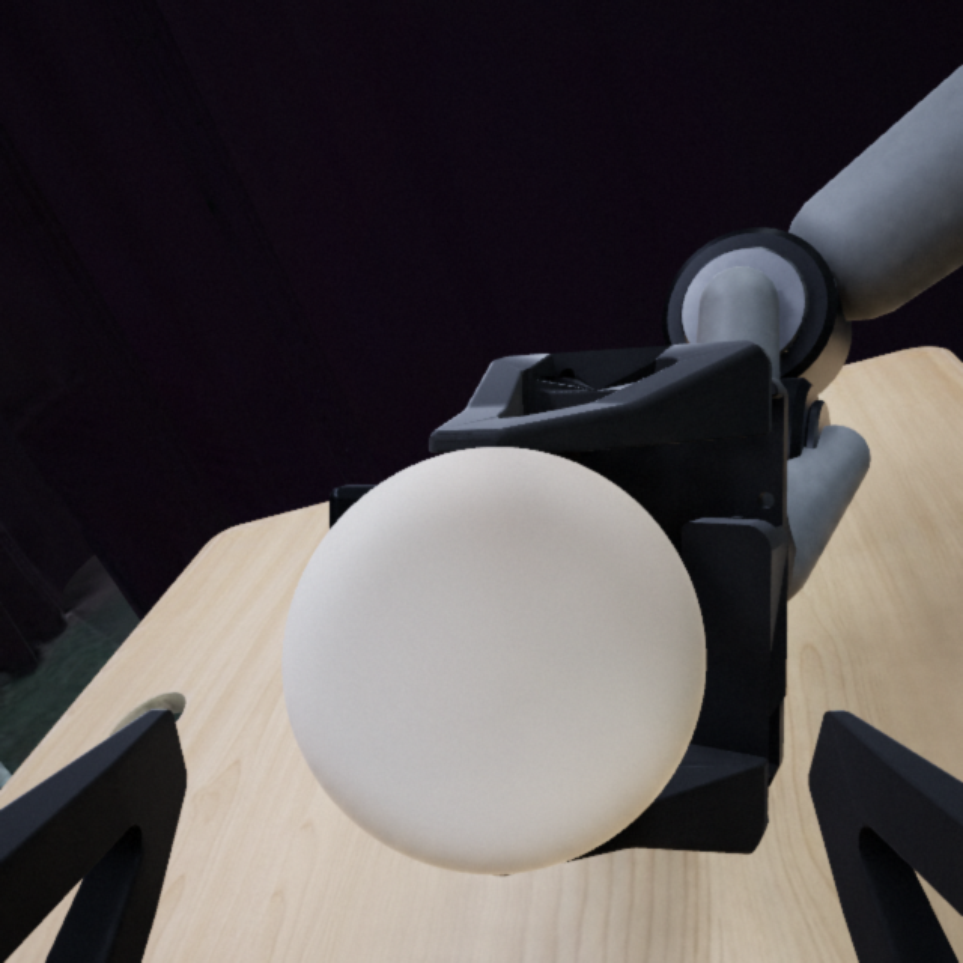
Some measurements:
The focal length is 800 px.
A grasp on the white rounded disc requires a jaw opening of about 2.5 inches.
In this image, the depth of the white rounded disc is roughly 4.5 inches.
